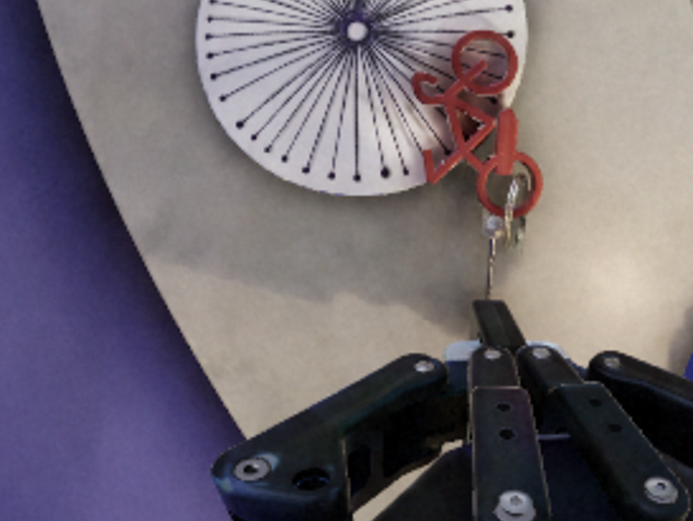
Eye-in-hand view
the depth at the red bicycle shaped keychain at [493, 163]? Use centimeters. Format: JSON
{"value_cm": 14.0}
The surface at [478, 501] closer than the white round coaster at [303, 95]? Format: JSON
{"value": true}
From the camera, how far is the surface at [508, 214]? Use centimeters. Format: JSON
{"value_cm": 13.6}
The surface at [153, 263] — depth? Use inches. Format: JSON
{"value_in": 7.0}
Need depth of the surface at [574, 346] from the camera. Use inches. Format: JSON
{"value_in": 6.8}
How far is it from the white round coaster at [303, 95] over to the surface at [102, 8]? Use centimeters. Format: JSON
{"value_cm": 8.6}
